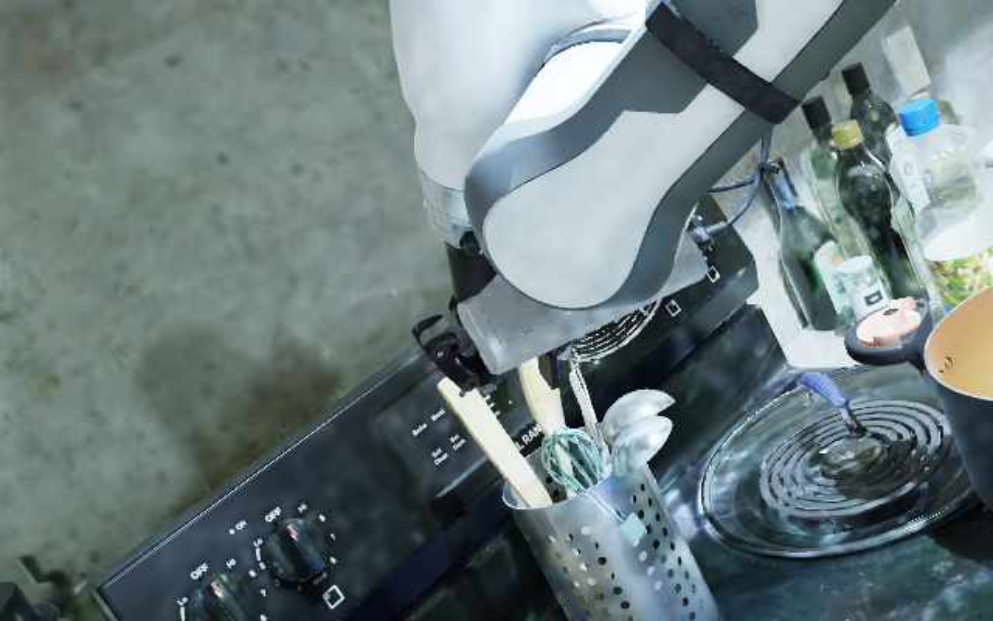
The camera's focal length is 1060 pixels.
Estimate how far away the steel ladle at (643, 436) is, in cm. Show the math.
True span ≈ 5.4 cm
Edge pixels: (613, 467), (663, 417)
Apparent span = √((663 - 613)² + (467 - 417)²) = 71 px
Depth = focal length × true span / apparent span = 1060 × 5.4 / 71 = 80.6 cm
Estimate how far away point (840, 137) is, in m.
1.307
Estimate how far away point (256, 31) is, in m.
1.008
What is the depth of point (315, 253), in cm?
103.2
